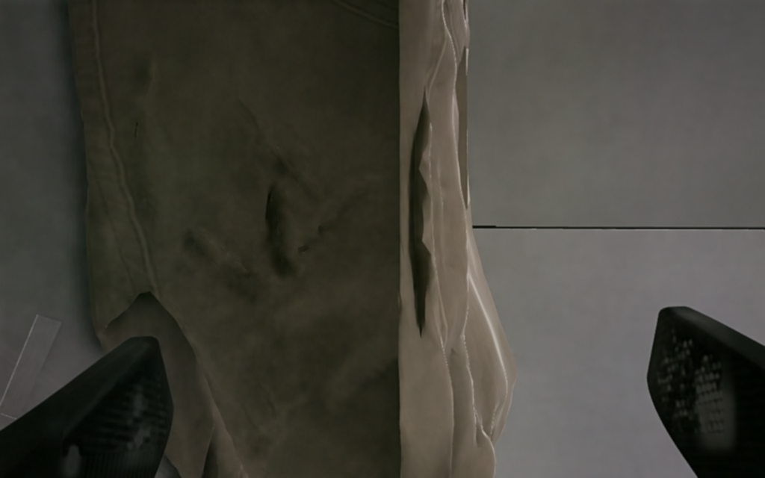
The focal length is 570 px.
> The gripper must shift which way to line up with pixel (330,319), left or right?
left
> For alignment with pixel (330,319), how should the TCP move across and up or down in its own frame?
left by 0.024 m, then down by 0.053 m
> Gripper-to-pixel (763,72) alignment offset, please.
right by 0.258 m, then up by 0.012 m
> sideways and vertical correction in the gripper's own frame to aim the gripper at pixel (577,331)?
right by 0.158 m, then down by 0.190 m
